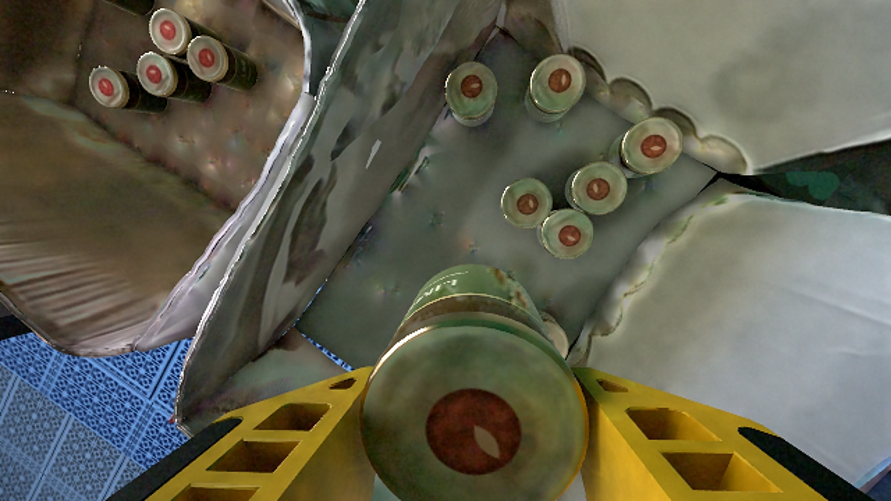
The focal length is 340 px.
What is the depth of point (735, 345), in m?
0.250
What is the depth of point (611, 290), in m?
0.371
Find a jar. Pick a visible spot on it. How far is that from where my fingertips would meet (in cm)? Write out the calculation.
Where the fingertips would meet: at (472, 381), depth ~ 9.3 cm
Jar: at (442, 379), depth ~ 7.0 cm
Forward = object depth - fingertip depth = 7.0 - 9.3 = -2.3 cm
Right of the fingertips ~ -0.8 cm
Down from the fingertips ~ -0.9 cm
Total distance = sqrt(forward**2 + right**2 + down**2) = sqrt((-2.3)**2 + (-0.8)**2 + (-0.9)**2) = 2.6 cm
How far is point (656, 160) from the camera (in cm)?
29.9
